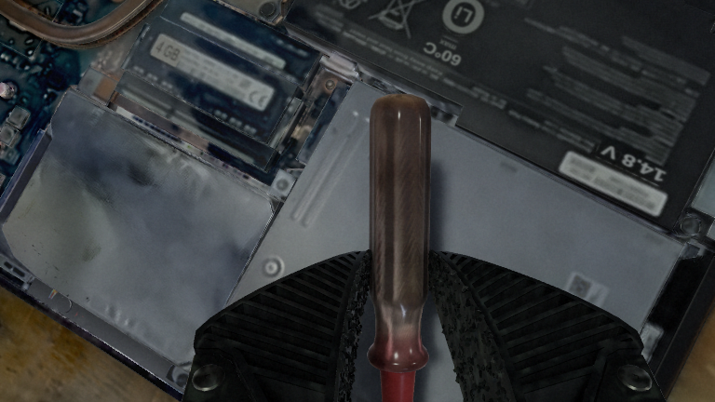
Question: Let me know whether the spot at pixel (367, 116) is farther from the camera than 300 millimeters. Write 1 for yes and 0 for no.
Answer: 0

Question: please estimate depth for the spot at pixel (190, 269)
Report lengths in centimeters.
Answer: 20.5 centimeters

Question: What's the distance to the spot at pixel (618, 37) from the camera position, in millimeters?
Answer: 191 millimeters

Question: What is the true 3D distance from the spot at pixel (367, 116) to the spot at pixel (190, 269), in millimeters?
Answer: 87 millimeters

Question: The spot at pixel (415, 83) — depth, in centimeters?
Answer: 19.8 centimeters

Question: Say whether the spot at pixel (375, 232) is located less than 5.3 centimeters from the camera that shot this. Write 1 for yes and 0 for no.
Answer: 0

